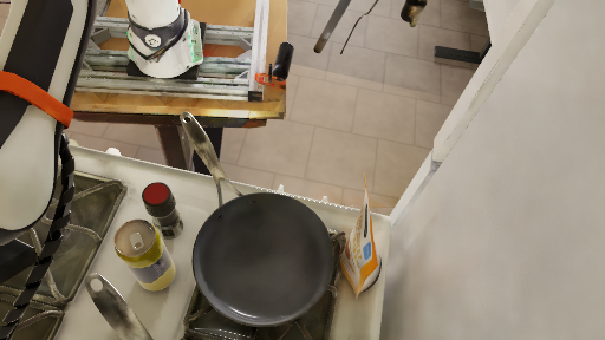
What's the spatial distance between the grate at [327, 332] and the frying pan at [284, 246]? 0.146 m.
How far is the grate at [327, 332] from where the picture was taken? 0.637 m.
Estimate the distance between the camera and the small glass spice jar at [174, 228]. 0.669 m.
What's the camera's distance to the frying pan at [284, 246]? 0.669 m.
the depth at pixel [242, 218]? 0.680 m.
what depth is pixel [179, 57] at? 1.023 m.
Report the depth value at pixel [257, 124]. 1.133 m.
